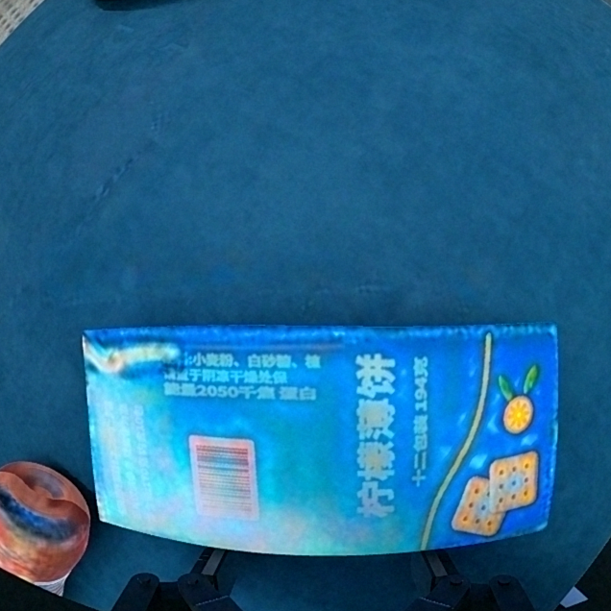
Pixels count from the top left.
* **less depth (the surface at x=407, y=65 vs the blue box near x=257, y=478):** blue box near x=257, y=478
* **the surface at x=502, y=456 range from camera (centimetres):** 13.3
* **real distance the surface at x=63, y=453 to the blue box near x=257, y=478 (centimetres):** 13.6
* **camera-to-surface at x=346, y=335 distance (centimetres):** 14.4
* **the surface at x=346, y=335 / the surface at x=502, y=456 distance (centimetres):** 8.6
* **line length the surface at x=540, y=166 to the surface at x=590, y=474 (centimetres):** 19.1
